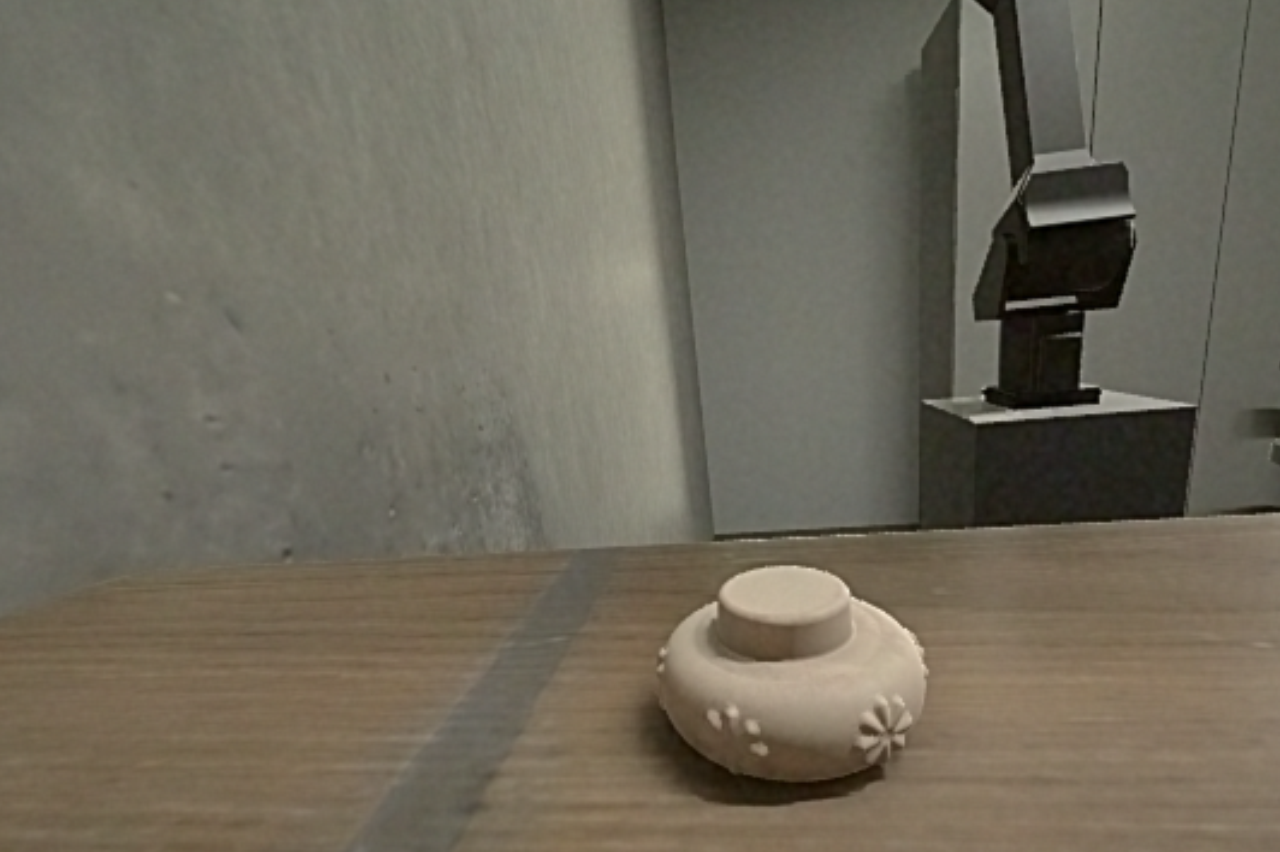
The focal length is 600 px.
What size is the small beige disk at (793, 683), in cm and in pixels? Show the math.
Physical size: about 4.7 cm
Endpoints: (695, 611), (890, 754)
Size in pixels = sqrt((890 - 695)^2 + (754 - 611)^2) = 242 px
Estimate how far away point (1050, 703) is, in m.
0.116
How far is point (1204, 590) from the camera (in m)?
0.153
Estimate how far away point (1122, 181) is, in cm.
39.7
